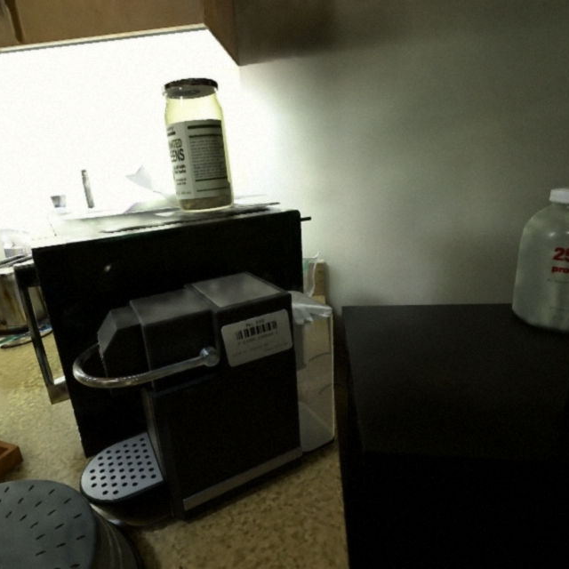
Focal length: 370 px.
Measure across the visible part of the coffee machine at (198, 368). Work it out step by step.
Actual span ≈ 24.9 cm
Endpoints: (162, 293), (256, 486)
Apparent span = sqrt((256 - 162)^2 + (486 - 293)^2) = 215 px
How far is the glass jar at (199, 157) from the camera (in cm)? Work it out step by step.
Actual span ≈ 17.4 cm
Endpoints: (190, 85), (206, 211)
Apparent span = sqrt((206 - 190)^2 + (211 - 85)^2) = 127 px
Depth = focal length * actual span / apparent span = 370 * 17.4 / 127 = 50.7 cm
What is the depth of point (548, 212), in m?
0.782
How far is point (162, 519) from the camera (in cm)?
41.2
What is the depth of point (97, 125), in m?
1.001
